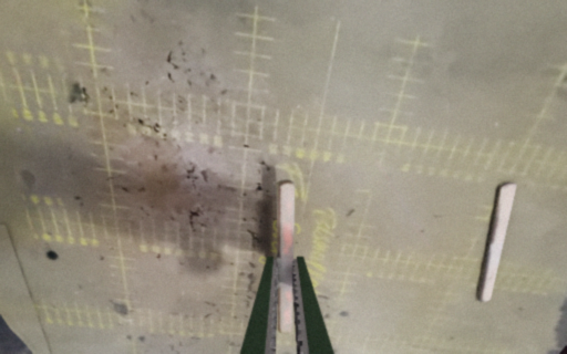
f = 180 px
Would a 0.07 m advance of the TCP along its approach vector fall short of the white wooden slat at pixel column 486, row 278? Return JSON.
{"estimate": false}
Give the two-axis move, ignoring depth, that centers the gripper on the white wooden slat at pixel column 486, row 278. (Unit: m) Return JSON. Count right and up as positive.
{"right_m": 0.188, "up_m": -0.033}
